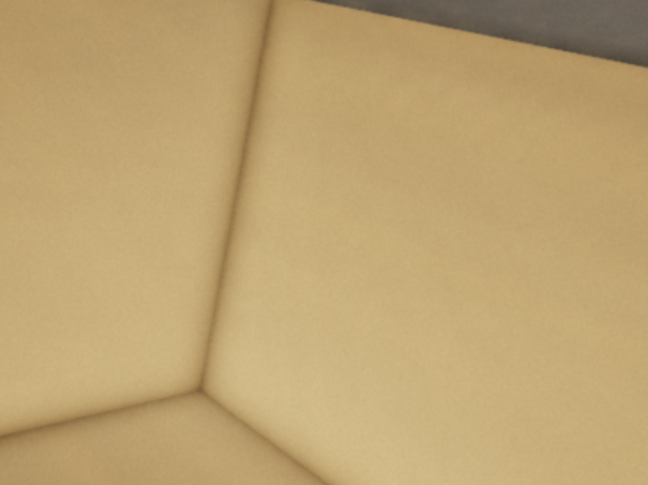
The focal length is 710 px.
Q: Is the spot at pixel [556, 225] nearer to the point the photo was taken from than the spot at pixel [300, 34]?
A: Yes
Q: What's the depth of the spot at pixel [603, 161] in this frame? (Unit: millimetres)
A: 266
Q: Tell me how far into the scene the spot at pixel [634, 279] sits, measured from the camera. (Unit: millimetres)
A: 258
